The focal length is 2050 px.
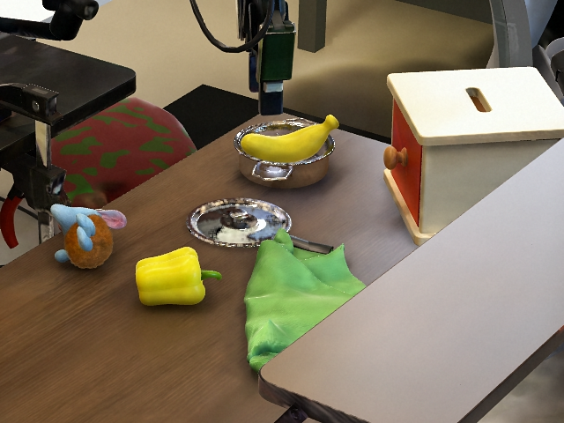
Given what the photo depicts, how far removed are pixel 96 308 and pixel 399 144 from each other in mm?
360

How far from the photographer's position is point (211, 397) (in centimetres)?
165.5

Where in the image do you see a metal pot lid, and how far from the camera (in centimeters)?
(248,221), 192.1 centimeters

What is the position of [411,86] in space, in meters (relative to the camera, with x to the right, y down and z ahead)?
(0.123, -0.118, 1.948)

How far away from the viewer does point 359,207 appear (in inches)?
77.29

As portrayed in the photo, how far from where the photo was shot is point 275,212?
1944mm

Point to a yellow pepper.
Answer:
[159,279]

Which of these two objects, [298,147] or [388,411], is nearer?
[388,411]

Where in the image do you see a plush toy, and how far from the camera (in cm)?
[92, 226], 182.0 cm

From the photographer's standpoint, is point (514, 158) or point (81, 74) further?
point (81, 74)

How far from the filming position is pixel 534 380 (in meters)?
3.00

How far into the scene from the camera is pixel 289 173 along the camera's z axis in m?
1.97

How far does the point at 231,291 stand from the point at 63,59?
426 millimetres

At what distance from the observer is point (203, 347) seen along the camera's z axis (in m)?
1.72

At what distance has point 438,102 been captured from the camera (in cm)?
191.5

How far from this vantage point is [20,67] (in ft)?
6.89

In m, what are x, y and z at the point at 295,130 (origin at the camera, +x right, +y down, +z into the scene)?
(0.014, -0.081, 2.057)

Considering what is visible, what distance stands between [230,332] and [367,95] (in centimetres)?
217.1

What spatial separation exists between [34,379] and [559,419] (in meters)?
1.39

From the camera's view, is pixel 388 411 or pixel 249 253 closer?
pixel 388 411
